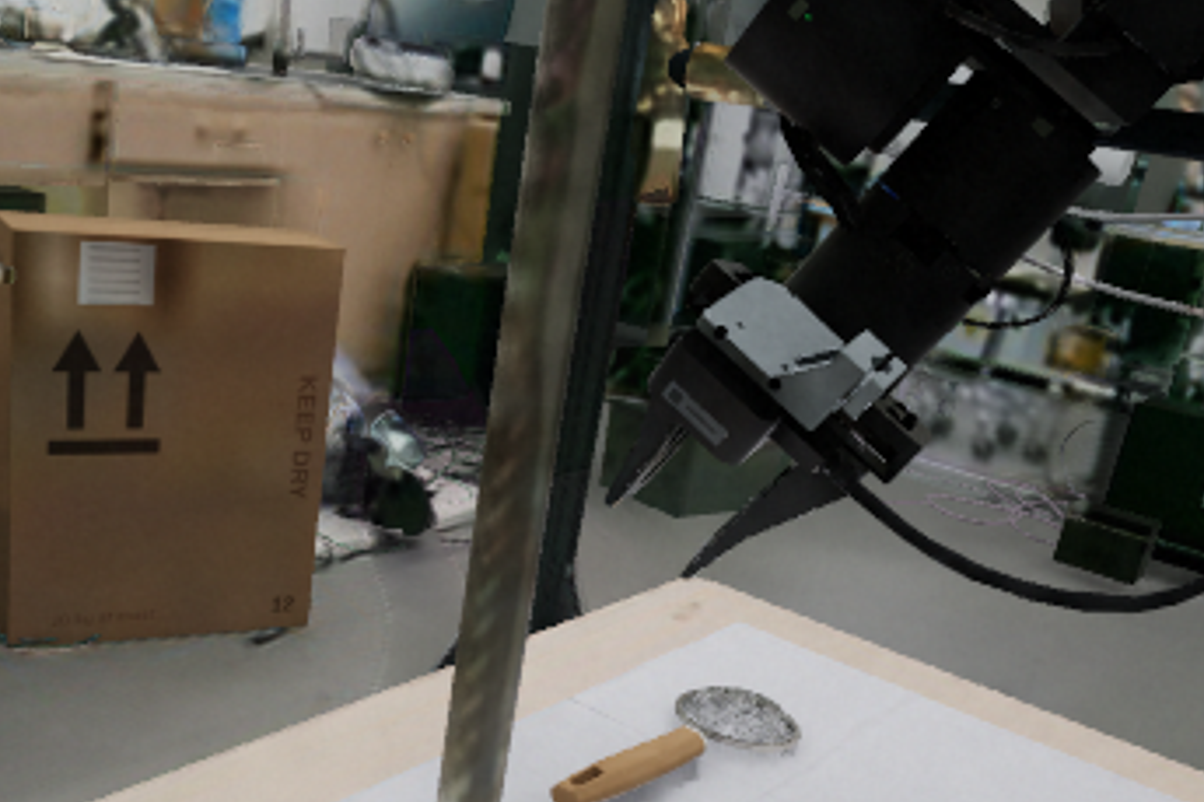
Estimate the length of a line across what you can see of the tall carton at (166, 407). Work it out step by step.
Physical size ≈ 66.4 cm
Endpoints: (163, 637), (169, 221)
Size in pixels = √((169 - 163)² + (637 - 221)²) = 416 px
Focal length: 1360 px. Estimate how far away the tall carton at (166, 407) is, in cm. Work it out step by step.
Distance from the camera = focal length · physical size / size in pixels = 1360 · 66.4 / 416 = 217.1 cm
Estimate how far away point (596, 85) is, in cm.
29.6
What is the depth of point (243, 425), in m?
2.160
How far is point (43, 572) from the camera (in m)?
2.105
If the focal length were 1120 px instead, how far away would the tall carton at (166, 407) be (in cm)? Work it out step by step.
Distance from the camera = focal length · physical size / size in pixels = 1120 · 66.4 / 416 = 178.8 cm
